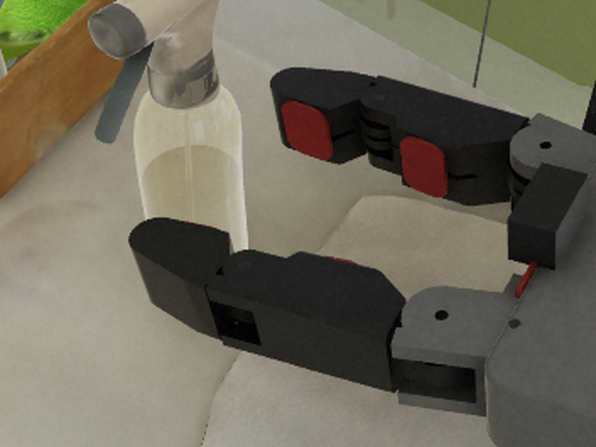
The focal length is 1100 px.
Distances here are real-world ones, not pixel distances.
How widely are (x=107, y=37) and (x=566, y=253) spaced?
0.704ft

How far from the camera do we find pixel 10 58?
73.1 centimetres

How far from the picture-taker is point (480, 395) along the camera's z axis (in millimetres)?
459

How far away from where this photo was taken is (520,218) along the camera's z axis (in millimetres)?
461

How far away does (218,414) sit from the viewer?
1.869ft

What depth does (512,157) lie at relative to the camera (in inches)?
20.94

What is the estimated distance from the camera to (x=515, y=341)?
0.441 meters

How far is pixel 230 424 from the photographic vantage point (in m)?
0.565

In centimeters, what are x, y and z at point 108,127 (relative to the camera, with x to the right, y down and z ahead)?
(-8.3, -4.2, 50.1)

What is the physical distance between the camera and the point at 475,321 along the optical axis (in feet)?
1.493

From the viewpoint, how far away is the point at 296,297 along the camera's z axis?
0.481m

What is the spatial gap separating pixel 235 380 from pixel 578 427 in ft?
0.722

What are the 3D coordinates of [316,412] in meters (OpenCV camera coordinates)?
(0.010, 0.099, 0.571)

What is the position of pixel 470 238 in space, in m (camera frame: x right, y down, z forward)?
(0.106, 0.009, 0.665)
